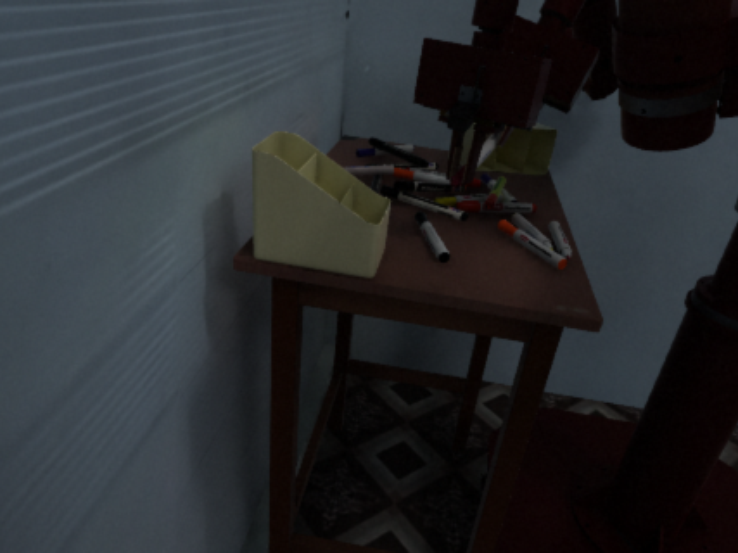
<question>Which sits further from the lens, the cream organiser tray @ x=315, y=199 or the marker @ x=562, y=263?</question>
<answer>The marker.</answer>
<question>Which is at a greater distance from the camera, the spot at x=408, y=35 or the spot at x=239, y=59?</question>
<answer>The spot at x=408, y=35.</answer>
<question>What's the depth to the spot at x=572, y=178? Answer in inches.</question>
<answer>55.0 inches.</answer>
<question>how far is it the spot at x=419, y=130 to the marker @ x=562, y=263
Answer in inches.</question>
<answer>30.7 inches.</answer>
<question>Compared with the spot at x=21, y=116, is the spot at x=277, y=408 closer to the camera? Answer yes or no.</question>
<answer>No.</answer>
<question>Please tell me whether the spot at x=135, y=481 or the spot at x=419, y=130 is farther from the camera.</question>
<answer>The spot at x=419, y=130.</answer>
<question>how far is the spot at x=135, y=481 from the cream organiser tray @ x=315, y=199 in real life
Answer in inches.</question>
<answer>14.3 inches.</answer>
<question>The spot at x=21, y=116 is how far from the spot at x=239, y=59? Answer in inches.</question>
<answer>15.1 inches.</answer>
